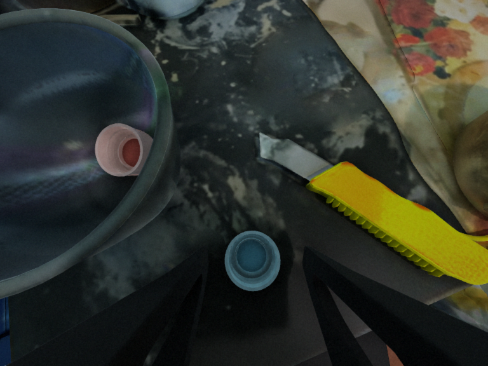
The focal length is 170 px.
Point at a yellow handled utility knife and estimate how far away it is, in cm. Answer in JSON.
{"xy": [409, 228], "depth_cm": 10.3}
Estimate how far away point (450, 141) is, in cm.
13.0
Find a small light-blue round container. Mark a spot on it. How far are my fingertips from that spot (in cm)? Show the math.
Where the fingertips would meet: pixel (255, 255), depth ≈ 10.0 cm
Small light-blue round container: pixel (259, 269), depth ≈ 10.5 cm
Ahead = object depth − fingertip depth = 10.5 − 10.0 = 0.5 cm
Right of the fingertips ≈ 0.3 cm
Down from the fingertips ≈ 1.1 cm
Straight-line distance = √(ahead² + right² + down²) = √(0.5² + 0.3² + 1.1²) = 1.2 cm
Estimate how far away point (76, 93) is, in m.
0.098
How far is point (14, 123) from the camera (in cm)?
9.0
